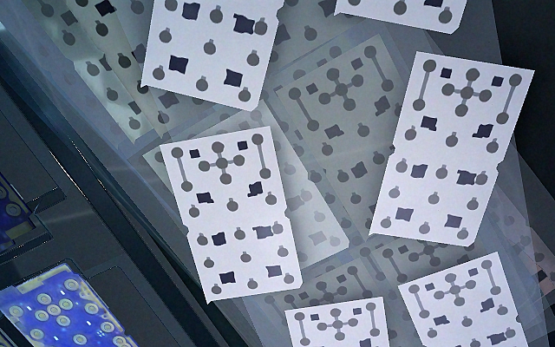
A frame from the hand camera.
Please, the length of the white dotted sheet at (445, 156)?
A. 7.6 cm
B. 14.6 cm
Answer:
A
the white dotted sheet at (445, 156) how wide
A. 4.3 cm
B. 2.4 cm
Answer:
A
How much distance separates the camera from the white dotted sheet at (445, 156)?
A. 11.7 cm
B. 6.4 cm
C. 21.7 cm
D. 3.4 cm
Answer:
C
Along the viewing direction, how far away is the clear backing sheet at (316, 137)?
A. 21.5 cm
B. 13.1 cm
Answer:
A
